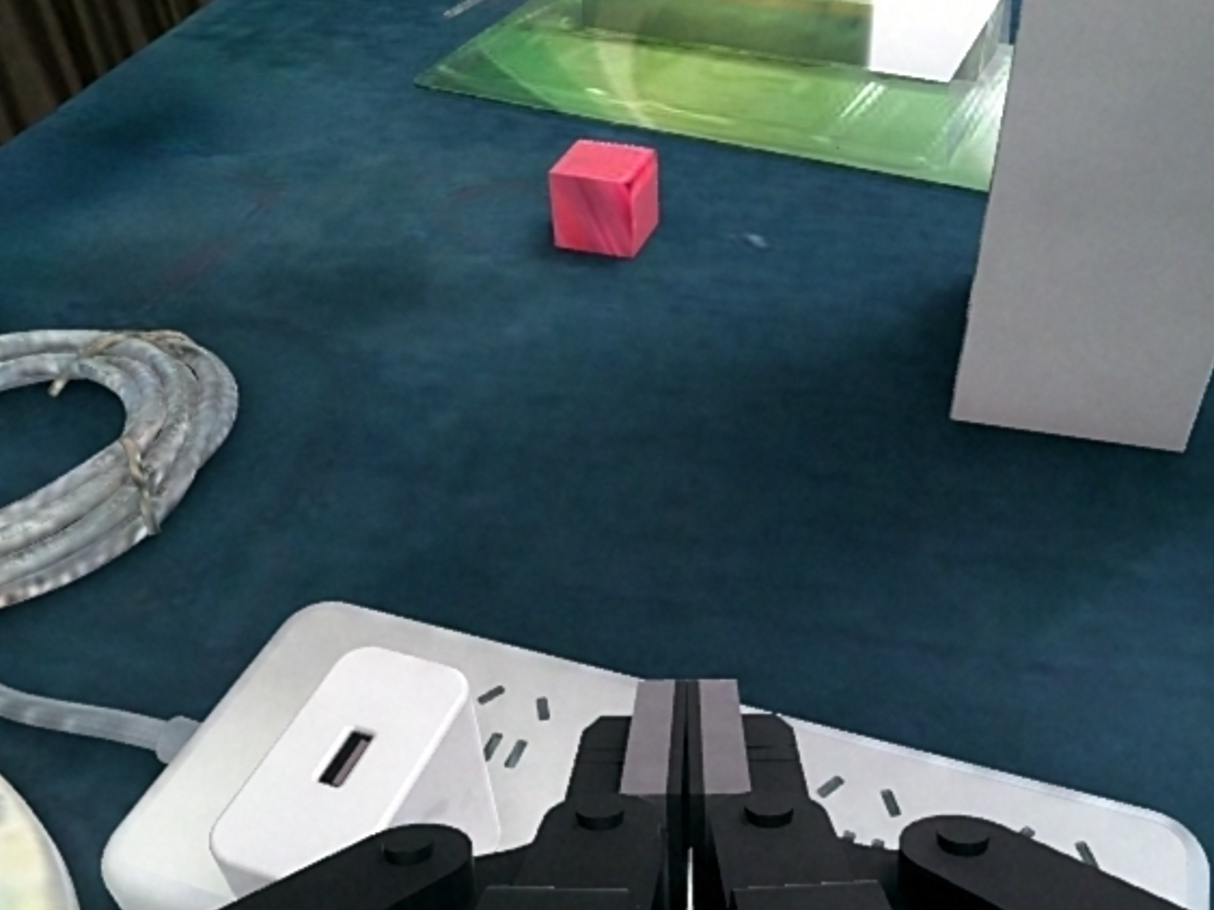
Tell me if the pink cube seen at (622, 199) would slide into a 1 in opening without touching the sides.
no
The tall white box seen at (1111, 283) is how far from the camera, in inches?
It's roughly 14.2 in from the lens.
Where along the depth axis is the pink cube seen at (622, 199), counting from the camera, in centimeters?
It's 47.6 cm away.
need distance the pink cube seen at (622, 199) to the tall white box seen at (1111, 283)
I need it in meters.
Approximately 0.207 m.
